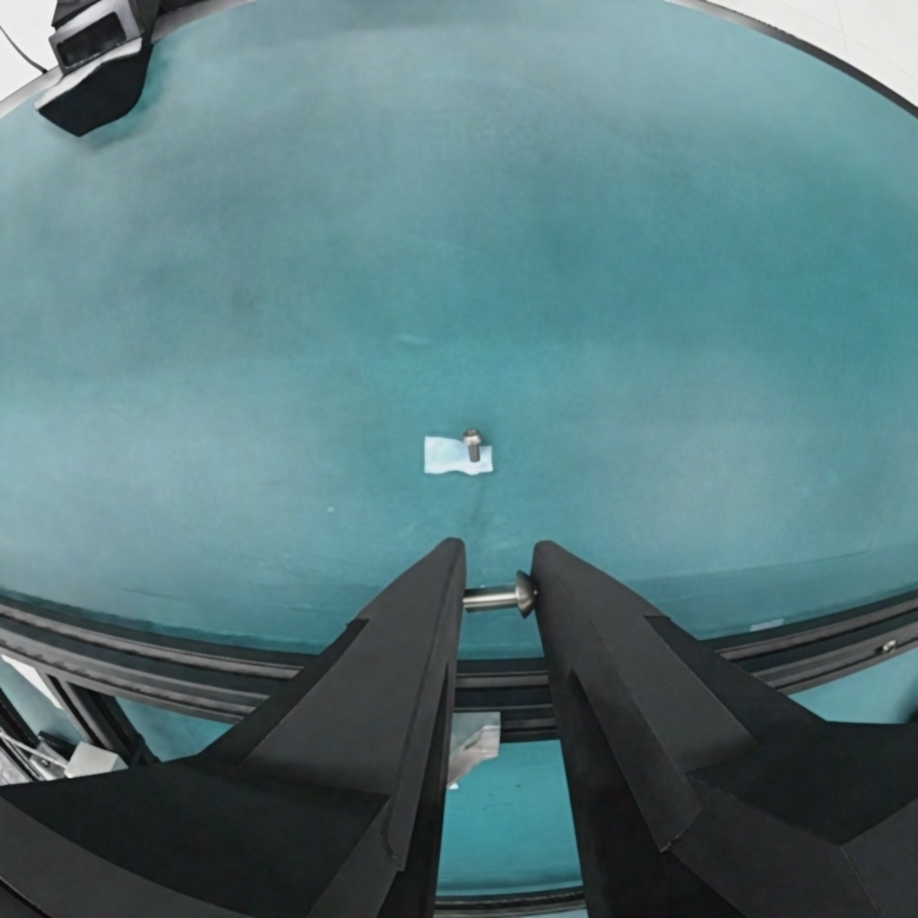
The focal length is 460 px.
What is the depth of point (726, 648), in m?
0.13
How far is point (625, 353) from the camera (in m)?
0.11
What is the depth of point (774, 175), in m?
0.09
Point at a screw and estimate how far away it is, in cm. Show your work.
Location: (509, 592)
Opposite edges: (471, 588), (537, 596)
Apparent size = sqrt((537 - 471)^2 + (596 - 588)^2) = 66 px
Actual size ≈ 1.2 cm
Depth = focal length * actual size / apparent size = 460 * 1.2 / 66 = 8.4 cm
